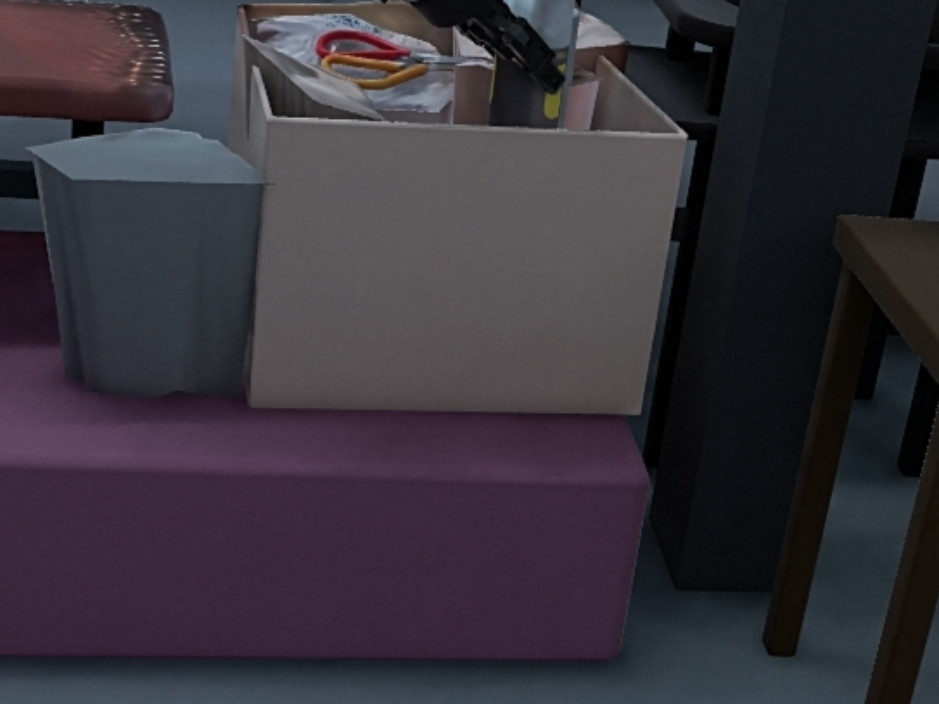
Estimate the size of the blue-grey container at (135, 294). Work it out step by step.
Physical size ~ 24.1 cm
Edges: (145, 128), (183, 392)
Size in pixels = sqrt((183 - 145)**2 + (392 - 128)**2) = 267 px
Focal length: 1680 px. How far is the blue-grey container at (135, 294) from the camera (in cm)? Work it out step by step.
Depth = focal length * physical size / size in pixels = 1680 * 24.1 / 267 = 151.6 cm
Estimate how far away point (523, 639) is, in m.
1.57
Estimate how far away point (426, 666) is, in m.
1.56
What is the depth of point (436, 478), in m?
1.48
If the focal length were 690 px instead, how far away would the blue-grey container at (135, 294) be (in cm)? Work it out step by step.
Depth = focal length * physical size / size in pixels = 690 * 24.1 / 267 = 62.3 cm
